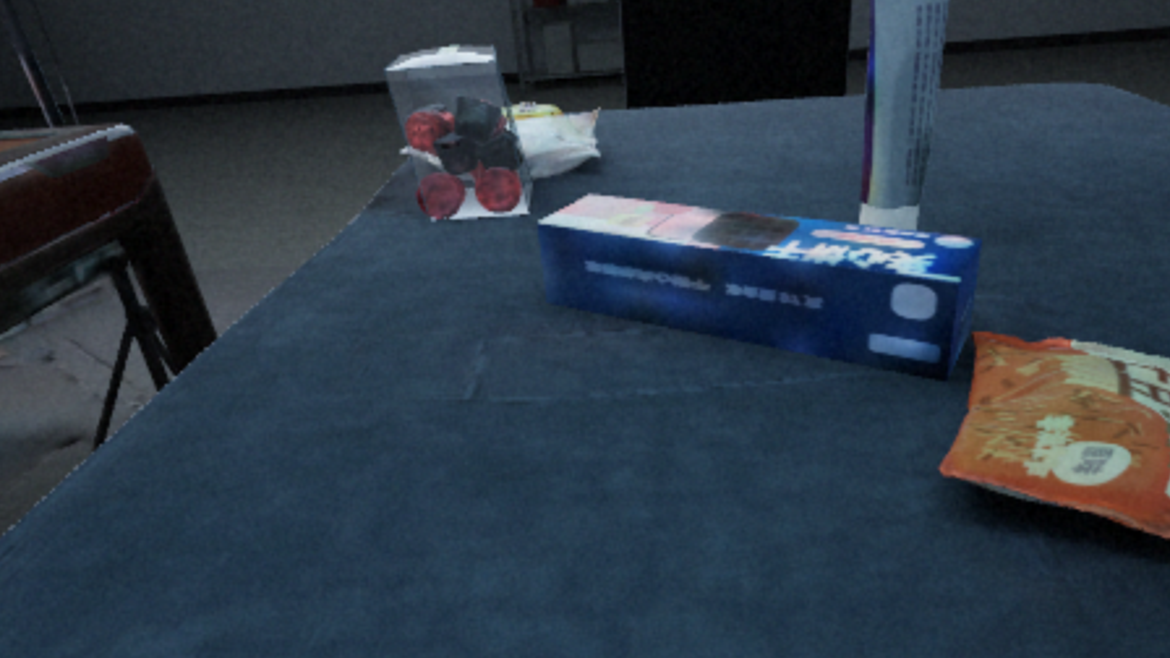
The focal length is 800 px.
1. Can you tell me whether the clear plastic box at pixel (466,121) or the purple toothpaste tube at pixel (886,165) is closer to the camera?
the purple toothpaste tube
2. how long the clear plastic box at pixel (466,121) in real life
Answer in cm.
12.0 cm
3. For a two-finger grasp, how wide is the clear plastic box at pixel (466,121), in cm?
8.0 cm
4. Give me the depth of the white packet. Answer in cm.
67.7 cm
